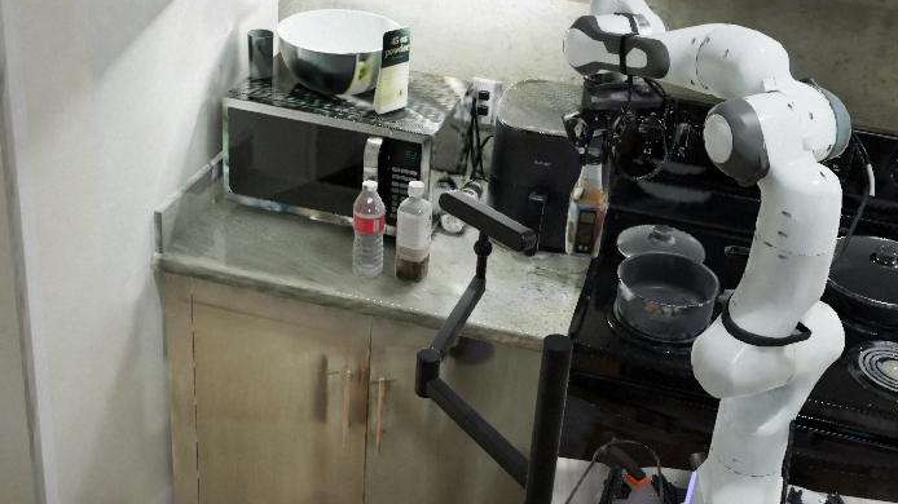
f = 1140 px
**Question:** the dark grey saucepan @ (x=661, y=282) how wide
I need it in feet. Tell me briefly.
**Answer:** Looks like 0.6 ft.

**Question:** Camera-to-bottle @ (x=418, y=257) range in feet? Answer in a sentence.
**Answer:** The depth is 7.6 ft.

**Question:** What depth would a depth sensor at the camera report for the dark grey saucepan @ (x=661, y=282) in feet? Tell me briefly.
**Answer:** Somewhere near 7.5 ft.

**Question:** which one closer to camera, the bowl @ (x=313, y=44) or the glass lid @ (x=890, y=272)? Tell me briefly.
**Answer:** the glass lid

